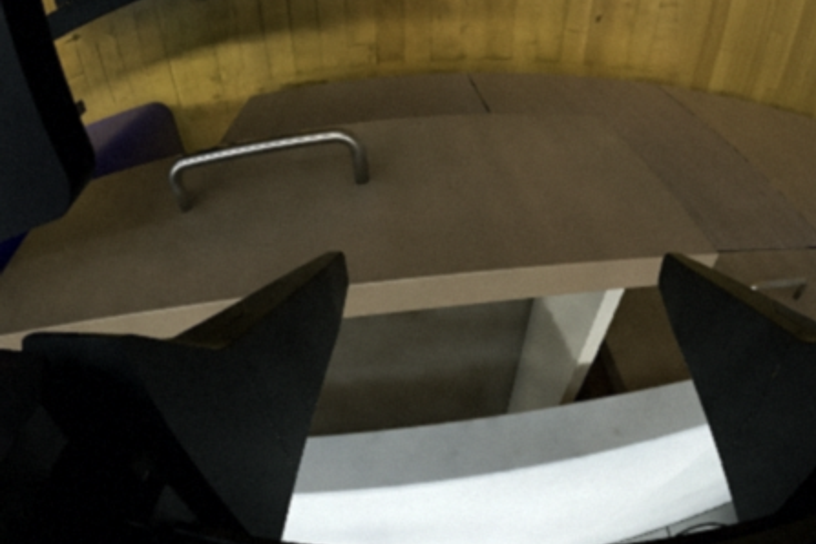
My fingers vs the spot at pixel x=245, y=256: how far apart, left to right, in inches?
4.3 in left

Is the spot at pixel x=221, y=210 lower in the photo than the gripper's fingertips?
no

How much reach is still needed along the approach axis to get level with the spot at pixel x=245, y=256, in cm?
roughly 5.6 cm

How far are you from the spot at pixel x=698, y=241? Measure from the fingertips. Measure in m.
roughly 0.132 m

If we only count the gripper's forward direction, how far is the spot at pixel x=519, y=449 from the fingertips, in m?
roughly 0.052 m

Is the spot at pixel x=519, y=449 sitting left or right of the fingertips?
right

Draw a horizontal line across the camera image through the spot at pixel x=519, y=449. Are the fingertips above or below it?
above

